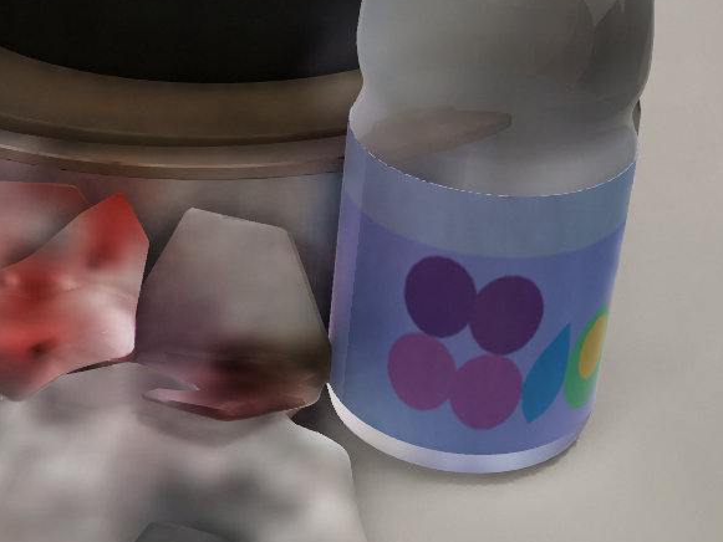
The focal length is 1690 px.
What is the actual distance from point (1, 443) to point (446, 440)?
9.6 cm

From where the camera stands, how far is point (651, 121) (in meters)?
0.544

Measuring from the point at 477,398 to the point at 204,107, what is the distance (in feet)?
0.301

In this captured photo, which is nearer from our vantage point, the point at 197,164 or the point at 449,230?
the point at 449,230

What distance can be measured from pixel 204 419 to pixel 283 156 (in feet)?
0.199

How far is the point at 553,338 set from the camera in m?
0.358

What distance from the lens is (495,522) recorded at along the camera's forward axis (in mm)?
363

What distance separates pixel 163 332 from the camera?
0.374m

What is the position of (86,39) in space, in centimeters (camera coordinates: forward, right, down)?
(39.3, -6.4, -5.4)

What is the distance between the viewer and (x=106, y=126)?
375mm

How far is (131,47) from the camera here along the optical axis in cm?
39.1

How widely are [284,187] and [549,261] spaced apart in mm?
64

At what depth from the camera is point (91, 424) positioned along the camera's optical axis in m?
0.369

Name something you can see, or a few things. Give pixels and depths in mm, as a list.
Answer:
- clear bottle (487,276): 346 mm
- red angular scrap (106,248): 356 mm
- maroon-stained grey scrap (225,320): 374 mm

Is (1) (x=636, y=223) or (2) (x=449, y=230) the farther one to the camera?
(1) (x=636, y=223)

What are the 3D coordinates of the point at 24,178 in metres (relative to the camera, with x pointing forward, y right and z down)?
(0.378, -0.076, -0.021)

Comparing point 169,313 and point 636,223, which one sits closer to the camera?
point 169,313

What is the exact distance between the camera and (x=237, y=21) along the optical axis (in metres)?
0.388
